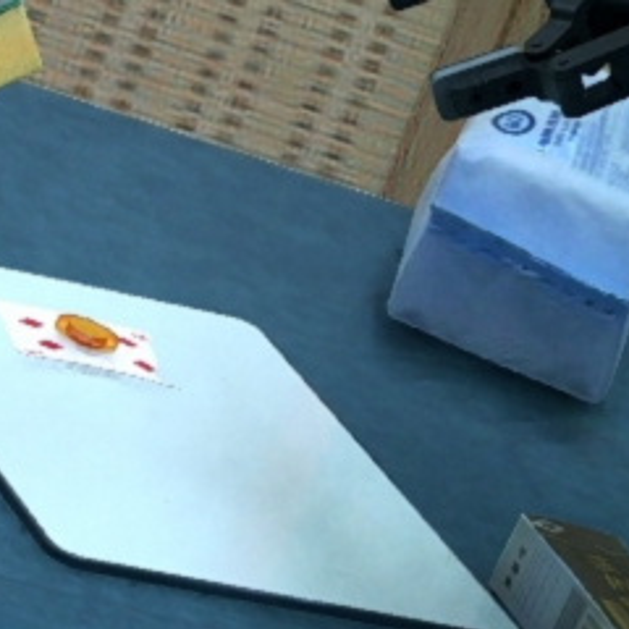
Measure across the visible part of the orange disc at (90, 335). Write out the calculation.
Physical span ~ 2.9 cm
Opposite edges: (57, 319), (116, 348)
Apparent span = sqrt((116 - 57)**2 + (348 - 319)**2) = 66 px
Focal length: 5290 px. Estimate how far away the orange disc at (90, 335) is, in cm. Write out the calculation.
Distance from the camera = focal length * physical span / apparent span = 5290 * 2.9 / 66 = 232.4 cm
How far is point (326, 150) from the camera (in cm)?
300.4
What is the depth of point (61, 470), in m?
2.149
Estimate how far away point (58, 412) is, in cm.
220.9
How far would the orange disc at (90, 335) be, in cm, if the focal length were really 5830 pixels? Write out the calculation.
Distance from the camera = focal length * physical span / apparent span = 5830 * 2.9 / 66 = 256.2 cm
